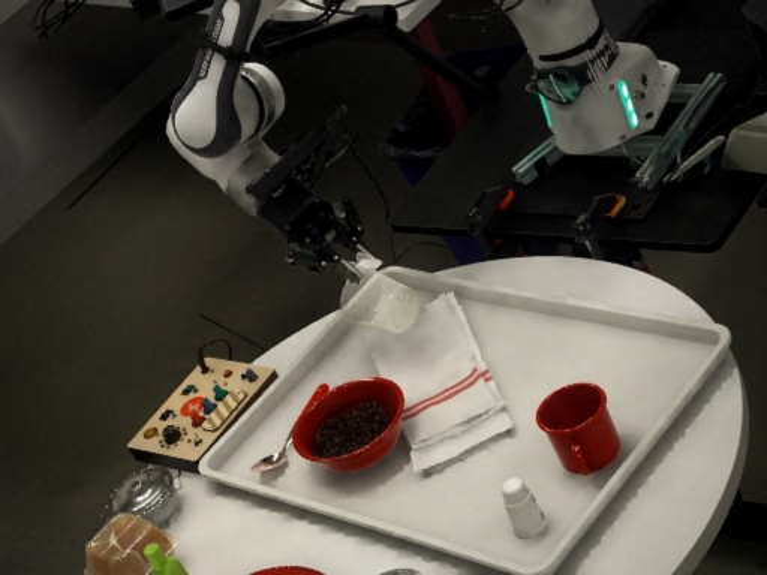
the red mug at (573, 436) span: 0.4 feet
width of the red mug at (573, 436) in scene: 0.3 feet
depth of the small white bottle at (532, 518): 8.3 feet
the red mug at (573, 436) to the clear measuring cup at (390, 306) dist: 1.3 feet
